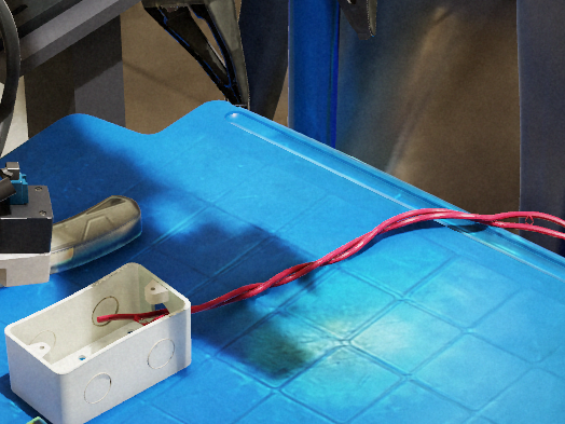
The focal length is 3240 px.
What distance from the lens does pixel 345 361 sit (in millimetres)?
1956

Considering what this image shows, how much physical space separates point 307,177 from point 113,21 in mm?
271

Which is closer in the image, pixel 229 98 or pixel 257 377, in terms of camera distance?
pixel 229 98

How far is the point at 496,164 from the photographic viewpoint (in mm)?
2875

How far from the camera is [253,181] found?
2.105 meters

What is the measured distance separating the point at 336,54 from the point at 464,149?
0.306 m

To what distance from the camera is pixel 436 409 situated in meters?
1.920

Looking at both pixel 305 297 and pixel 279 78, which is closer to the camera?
pixel 305 297

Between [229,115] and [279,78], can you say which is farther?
[279,78]

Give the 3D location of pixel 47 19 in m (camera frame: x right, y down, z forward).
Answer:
(-0.163, -0.133, 2.248)

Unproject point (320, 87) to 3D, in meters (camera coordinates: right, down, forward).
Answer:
(0.031, -0.101, 2.628)

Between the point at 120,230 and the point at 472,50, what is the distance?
1022 millimetres

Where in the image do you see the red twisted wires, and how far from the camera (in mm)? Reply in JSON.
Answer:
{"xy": [481, 219], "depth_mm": 2055}

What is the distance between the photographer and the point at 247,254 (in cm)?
204.3

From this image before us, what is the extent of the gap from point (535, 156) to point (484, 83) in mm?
262

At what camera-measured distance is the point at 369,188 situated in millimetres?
2104

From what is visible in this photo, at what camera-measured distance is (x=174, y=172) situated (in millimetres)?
2114

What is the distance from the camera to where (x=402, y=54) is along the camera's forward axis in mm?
3006

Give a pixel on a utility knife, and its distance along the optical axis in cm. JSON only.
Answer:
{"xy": [77, 242], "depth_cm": 202.5}

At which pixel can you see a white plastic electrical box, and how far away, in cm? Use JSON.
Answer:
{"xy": [129, 369], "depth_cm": 192.0}
